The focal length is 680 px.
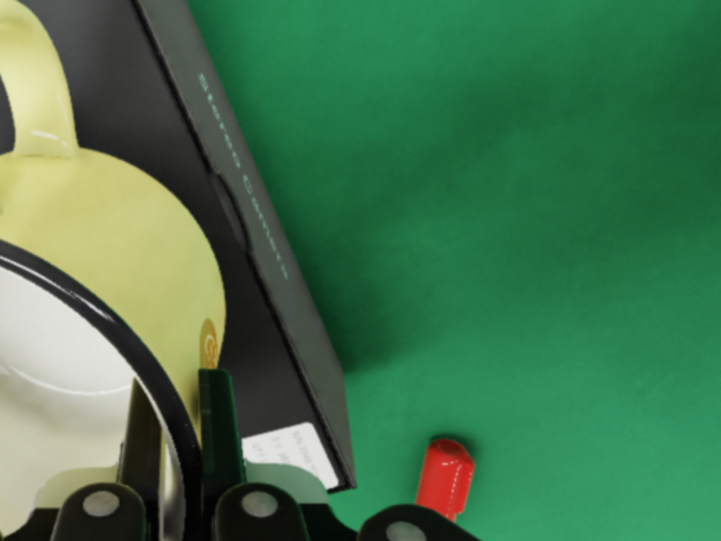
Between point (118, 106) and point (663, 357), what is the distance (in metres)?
0.233

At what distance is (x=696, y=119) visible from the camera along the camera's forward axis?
0.889 feet

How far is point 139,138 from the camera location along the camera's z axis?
177 millimetres

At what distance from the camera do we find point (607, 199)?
0.279m

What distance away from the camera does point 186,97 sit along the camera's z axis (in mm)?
177

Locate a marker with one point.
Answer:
[448,464]

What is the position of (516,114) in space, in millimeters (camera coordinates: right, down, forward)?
(49, -55, 264)

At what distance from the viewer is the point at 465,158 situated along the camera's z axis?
26.8 centimetres

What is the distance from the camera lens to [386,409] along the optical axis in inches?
12.01

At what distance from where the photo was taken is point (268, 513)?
0.296 feet

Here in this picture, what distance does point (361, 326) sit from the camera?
0.949 ft

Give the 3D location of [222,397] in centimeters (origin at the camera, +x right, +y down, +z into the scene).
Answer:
(-2.6, 2.3, 12.0)
